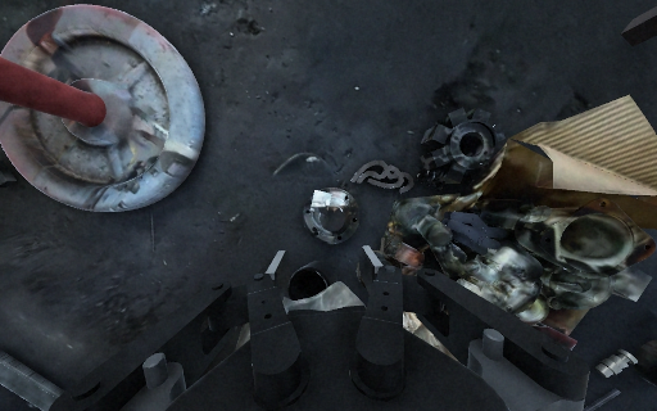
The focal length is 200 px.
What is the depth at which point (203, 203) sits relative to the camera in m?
0.247

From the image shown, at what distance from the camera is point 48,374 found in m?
0.200

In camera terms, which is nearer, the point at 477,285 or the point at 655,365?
the point at 477,285

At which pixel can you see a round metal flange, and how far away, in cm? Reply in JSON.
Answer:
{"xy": [322, 207], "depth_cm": 20.8}

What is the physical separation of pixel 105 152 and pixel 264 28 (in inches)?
9.06

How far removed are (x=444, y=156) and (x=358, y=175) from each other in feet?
0.305

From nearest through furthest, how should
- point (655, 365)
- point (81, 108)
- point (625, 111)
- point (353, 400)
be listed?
point (353, 400), point (625, 111), point (81, 108), point (655, 365)

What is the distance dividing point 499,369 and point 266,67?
30.3cm

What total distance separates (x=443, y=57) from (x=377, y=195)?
0.596 feet

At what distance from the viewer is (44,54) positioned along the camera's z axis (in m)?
0.217

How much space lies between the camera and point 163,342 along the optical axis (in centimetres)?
6.6

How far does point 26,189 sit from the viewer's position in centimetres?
24.2

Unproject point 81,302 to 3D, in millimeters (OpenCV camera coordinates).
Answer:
(-267, 105, 217)

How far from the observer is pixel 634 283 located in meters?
0.208

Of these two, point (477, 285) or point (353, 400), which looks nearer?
point (353, 400)

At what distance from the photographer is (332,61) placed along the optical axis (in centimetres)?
23.8

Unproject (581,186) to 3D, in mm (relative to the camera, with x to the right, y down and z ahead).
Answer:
(166, -12, 131)

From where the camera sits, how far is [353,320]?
73mm

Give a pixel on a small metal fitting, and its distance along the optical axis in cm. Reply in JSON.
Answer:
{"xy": [605, 369], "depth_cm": 26.2}
